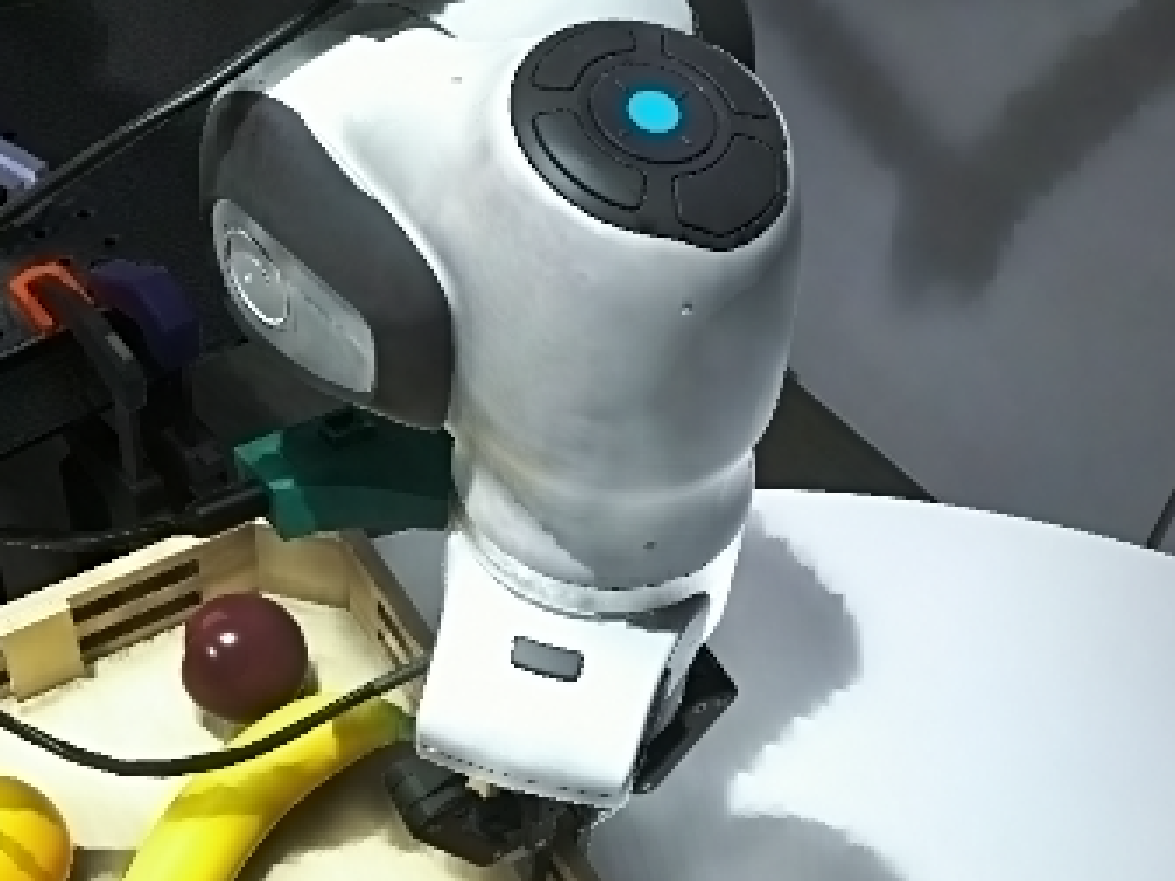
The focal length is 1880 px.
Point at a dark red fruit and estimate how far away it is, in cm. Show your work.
Pixel: (264, 648)
Endpoints: (182, 660), (307, 660)
Size in pixels = 307 − 182 = 125 px
Real size ≈ 5.1 cm
Depth = focal length × real size / size in pixels = 1880 × 5.1 / 125 = 76.7 cm
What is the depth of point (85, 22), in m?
1.068
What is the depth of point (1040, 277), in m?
1.596
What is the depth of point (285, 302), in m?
0.513
